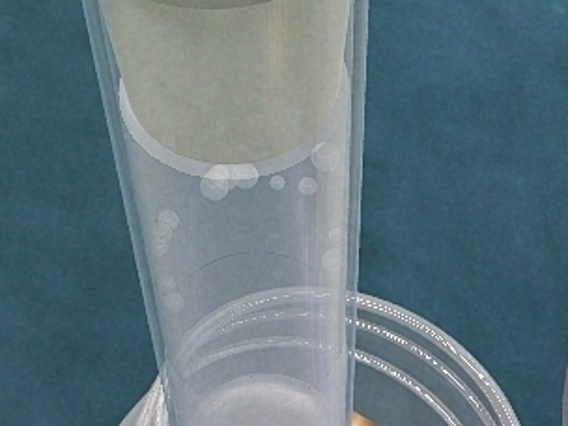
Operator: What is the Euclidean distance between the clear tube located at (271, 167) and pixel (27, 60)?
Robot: 27.9 centimeters
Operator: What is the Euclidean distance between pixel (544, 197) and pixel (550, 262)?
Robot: 2.5 centimeters
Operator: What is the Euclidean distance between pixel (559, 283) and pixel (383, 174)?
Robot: 5.5 centimeters
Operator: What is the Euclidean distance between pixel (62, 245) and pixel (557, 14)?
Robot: 19.7 centimeters
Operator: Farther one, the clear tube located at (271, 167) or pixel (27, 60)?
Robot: Pixel (27, 60) is more distant.
